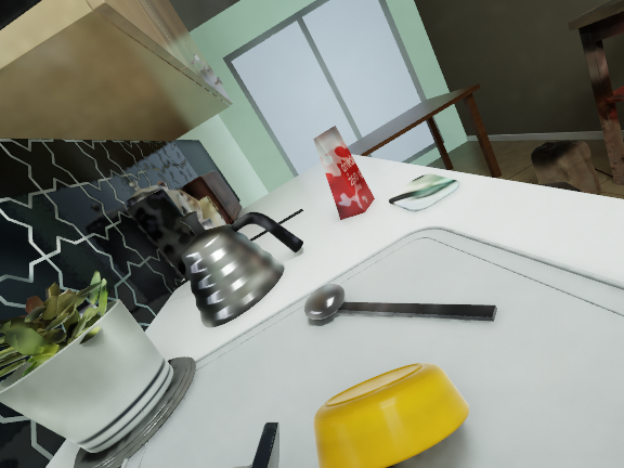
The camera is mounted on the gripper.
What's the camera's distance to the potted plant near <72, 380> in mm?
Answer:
Approx. 290 millimeters.
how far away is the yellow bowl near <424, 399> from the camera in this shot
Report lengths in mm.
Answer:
Approx. 127 millimeters.
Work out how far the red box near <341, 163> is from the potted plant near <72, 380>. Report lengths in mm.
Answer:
Approx. 437 millimeters.
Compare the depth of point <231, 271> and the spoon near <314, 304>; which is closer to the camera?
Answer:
The spoon near <314, 304>.
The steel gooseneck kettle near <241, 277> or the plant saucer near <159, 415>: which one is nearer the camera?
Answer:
The plant saucer.
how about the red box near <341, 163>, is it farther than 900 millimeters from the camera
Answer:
No.
